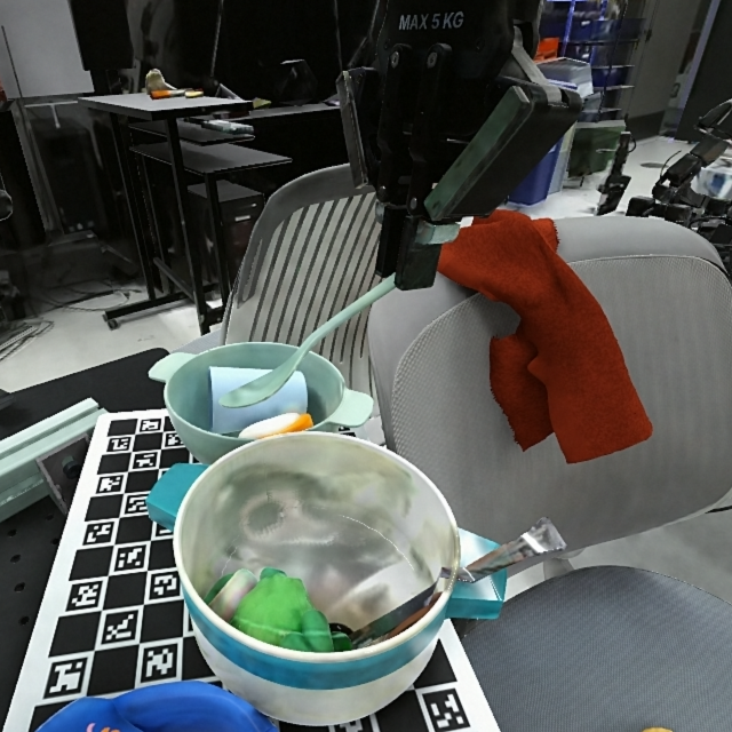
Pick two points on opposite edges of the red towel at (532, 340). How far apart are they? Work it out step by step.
Physical size ≈ 9.7 cm
Opposite edges: (489, 359), (602, 310)
Size in the image = √((602 - 489)² + (359 - 310)²) = 123 px
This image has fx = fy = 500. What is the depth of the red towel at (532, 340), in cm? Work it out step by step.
Distance = focal length × physical size / size in the image = 500 × 9.7 / 123 = 39.4 cm
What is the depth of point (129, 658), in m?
0.227
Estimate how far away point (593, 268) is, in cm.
49.7
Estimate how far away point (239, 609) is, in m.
0.216
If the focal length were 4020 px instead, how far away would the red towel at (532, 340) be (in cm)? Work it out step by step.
Distance = focal length × physical size / size in the image = 4020 × 9.7 / 123 = 317.0 cm
